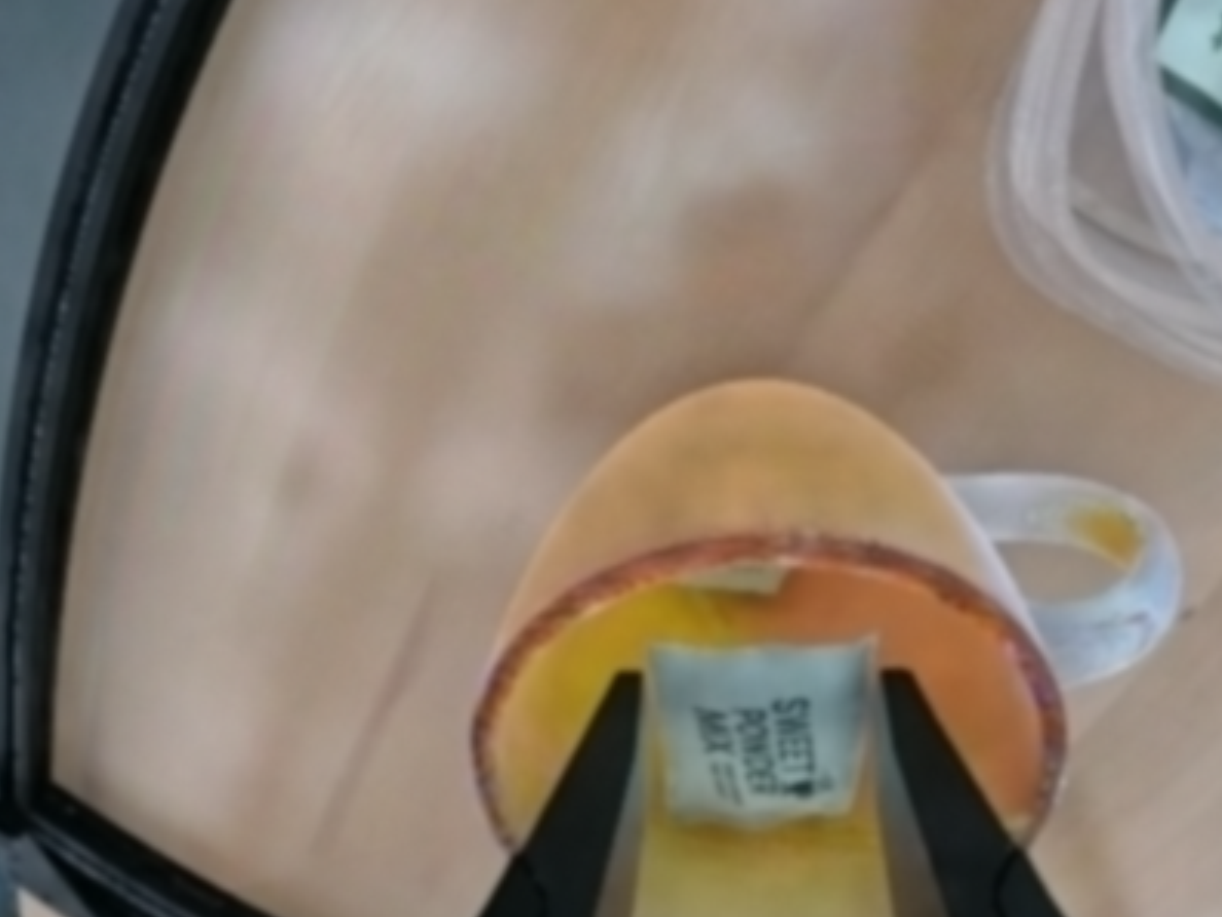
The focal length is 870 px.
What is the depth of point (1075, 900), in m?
0.276
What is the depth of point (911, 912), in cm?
10.1
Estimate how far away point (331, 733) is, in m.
0.244
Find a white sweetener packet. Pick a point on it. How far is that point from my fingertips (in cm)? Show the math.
Where the fingertips would meet: at (761, 685), depth ≈ 12.4 cm
White sweetener packet: at (779, 720), depth ≈ 12.2 cm
Forward = object depth − fingertip depth = 12.2 − 12.4 = -0.2 cm
Right of the fingertips ≈ 0.3 cm
Down from the fingertips ≈ 0.5 cm
Total distance = √(forward² + right² + down²) = √((-0.2)² + 0.3² + 0.5²) = 0.6 cm
